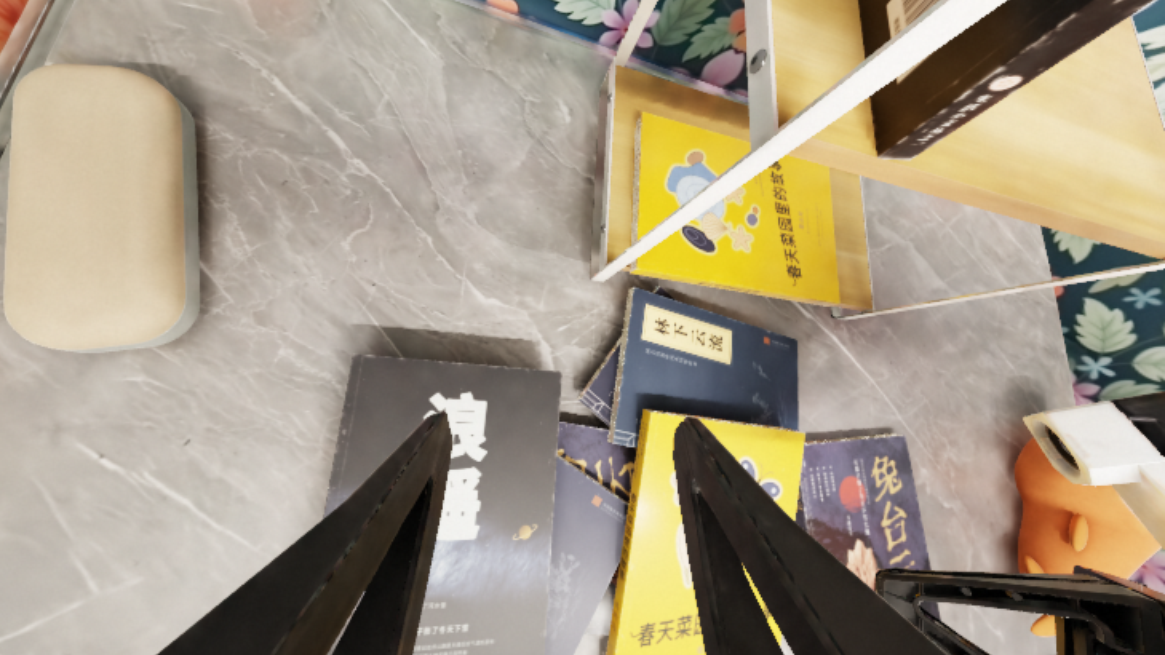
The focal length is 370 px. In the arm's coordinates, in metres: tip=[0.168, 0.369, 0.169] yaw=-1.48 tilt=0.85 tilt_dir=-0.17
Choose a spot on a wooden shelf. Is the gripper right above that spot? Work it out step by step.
Wooden shelf: pixel (1041, 162)
Where the gripper would land: (492, 402)
Error right in the picture: about 0.240 m
Error up in the picture: about 0.124 m
Picture right, in the arm's axes = (cos(yaw), sin(yaw)) = (cos(-1.48), sin(-1.48)) = (0.091, -0.996)
Picture up, in the arm's axes = (-sin(yaw), cos(yaw)) = (0.996, 0.091)
Move = error right * picture right + error up * picture up = 0.240 * (0.091, -0.996) + 0.124 * (0.996, 0.091) = (0.145, -0.228) m
Goal = tip + move = (0.168, 0.369) + (0.145, -0.228) = (0.313, 0.141) m
Distance to move = sqrt(0.145^2 + (-0.228)^2) = 0.270 m
Lined up (within 0.02 m)? 0.270 >= 0.02, so no
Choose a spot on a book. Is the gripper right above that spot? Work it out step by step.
Book: pixel (590, 396)
Where the gripper would land: (492, 402)
Error right in the picture: about 0.079 m
Error up in the picture: about 0.004 m
Picture right, in the arm's axes = (cos(yaw), sin(yaw)) = (cos(-1.48), sin(-1.48)) = (0.091, -0.996)
Picture up, in the arm's axes = (-sin(yaw), cos(yaw)) = (0.996, 0.091)
Move = error right * picture right + error up * picture up = 0.079 * (0.091, -0.996) + 0.004 * (0.996, 0.091) = (0.011, -0.078) m
Goal = tip + move = (0.168, 0.369) + (0.011, -0.078) = (0.179, 0.291) m
Distance to move = sqrt(0.011^2 + (-0.078)^2) = 0.079 m
Lined up (within 0.02 m)? 0.079 >= 0.02, so no
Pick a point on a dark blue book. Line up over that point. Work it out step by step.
Dark blue book: pixel (668, 366)
Where the gripper would land: (492, 402)
Error right in the picture: about 0.146 m
Error up in the picture: about 0.030 m
Picture right, in the arm's axes = (cos(yaw), sin(yaw)) = (cos(-1.48), sin(-1.48)) = (0.091, -0.996)
Picture up, in the arm's axes = (-sin(yaw), cos(yaw)) = (0.996, 0.091)
Move = error right * picture right + error up * picture up = 0.146 * (0.091, -0.996) + 0.030 * (0.996, 0.091) = (0.043, -0.143) m
Goal = tip + move = (0.168, 0.369) + (0.043, -0.143) = (0.211, 0.226) m
Distance to move = sqrt(0.043^2 + (-0.143)^2) = 0.149 m
Lined up before moving (within 0.02 m)? 0.149 >= 0.02, so no
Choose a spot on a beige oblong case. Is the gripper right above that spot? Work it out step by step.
Beige oblong case: pixel (95, 261)
Where the gripper would land: (492, 402)
Error right in the picture: about -0.225 m
Error up in the picture: about 0.077 m
Picture right, in the arm's axes = (cos(yaw), sin(yaw)) = (cos(-1.48), sin(-1.48)) = (0.091, -0.996)
Picture up, in the arm's axes = (-sin(yaw), cos(yaw)) = (0.996, 0.091)
Move = error right * picture right + error up * picture up = -0.225 * (0.091, -0.996) + 0.077 * (0.996, 0.091) = (0.056, 0.231) m
Goal = tip + move = (0.168, 0.369) + (0.056, 0.231) = (0.224, 0.600) m
Distance to move = sqrt(0.056^2 + 0.231^2) = 0.238 m
Lined up (within 0.02 m)? 0.238 >= 0.02, so no
